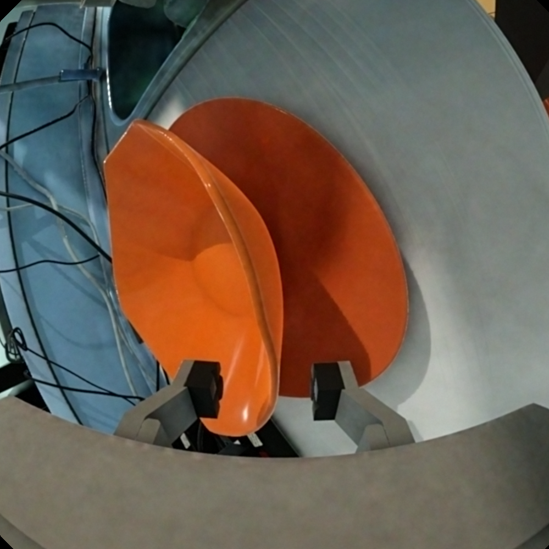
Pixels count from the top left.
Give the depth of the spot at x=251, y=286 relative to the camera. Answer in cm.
About 8.0 cm from the camera.

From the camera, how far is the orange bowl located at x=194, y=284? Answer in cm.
I'd say 22.0 cm.

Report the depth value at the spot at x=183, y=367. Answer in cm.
It's about 9.0 cm away.

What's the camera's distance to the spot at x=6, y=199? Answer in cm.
Roughly 28.1 cm from the viewpoint.

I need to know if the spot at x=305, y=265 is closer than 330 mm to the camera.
Yes

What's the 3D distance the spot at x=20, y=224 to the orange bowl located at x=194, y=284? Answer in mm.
416 mm

